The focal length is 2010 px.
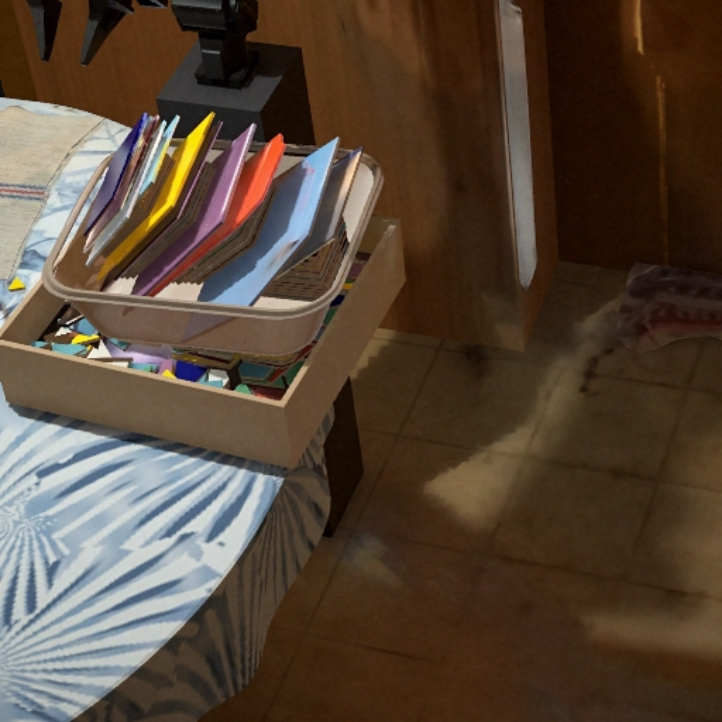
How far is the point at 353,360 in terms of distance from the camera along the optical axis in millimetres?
2067

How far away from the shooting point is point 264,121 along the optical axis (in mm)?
2451

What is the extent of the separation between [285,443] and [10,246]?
51.0 cm

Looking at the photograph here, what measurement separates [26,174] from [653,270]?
48.94 inches

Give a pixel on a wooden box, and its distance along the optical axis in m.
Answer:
(181, 422), 1.995 m

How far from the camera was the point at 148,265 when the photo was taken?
209.3 centimetres

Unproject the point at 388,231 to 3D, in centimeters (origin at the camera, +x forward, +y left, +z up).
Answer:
(209.7, -2.9, 13.5)

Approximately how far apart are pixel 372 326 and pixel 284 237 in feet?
0.582

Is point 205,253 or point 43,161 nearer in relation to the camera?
point 205,253

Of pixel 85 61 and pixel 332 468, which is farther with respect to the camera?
pixel 332 468

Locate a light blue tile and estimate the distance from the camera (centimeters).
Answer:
(285, 220), 200.4 centimeters

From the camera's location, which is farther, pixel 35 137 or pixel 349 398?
pixel 349 398

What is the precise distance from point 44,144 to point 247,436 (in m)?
0.627

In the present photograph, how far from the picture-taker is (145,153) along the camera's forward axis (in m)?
2.074

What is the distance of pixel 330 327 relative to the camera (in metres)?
1.994

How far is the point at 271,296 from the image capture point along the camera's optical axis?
6.723 ft

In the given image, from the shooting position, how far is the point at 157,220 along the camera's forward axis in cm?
200.3

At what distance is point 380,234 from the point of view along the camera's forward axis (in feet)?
6.984

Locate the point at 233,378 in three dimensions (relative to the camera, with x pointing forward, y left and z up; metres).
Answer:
(2.029, 0.129, -0.018)

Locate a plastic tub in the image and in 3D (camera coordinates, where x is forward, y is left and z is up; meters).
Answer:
(210,332), at (1.972, 0.148, 0.028)
